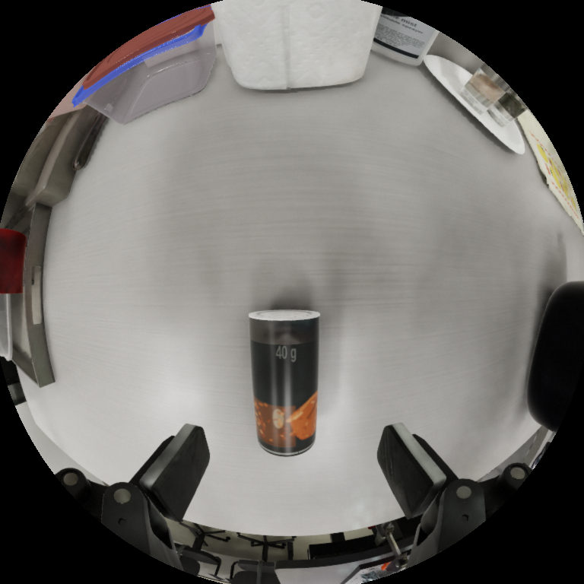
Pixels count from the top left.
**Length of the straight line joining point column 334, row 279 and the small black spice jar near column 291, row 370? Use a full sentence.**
Taking depth into account, point column 334, row 279 and the small black spice jar near column 291, row 370 are 6.9 centimeters apart.

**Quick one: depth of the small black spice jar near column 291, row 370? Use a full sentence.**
In camera coordinates, the small black spice jar near column 291, row 370 has a depth of 9.8 centimeters.

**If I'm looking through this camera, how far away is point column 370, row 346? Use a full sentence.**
Point column 370, row 346 appears at a camera distance of 13.8 centimeters.

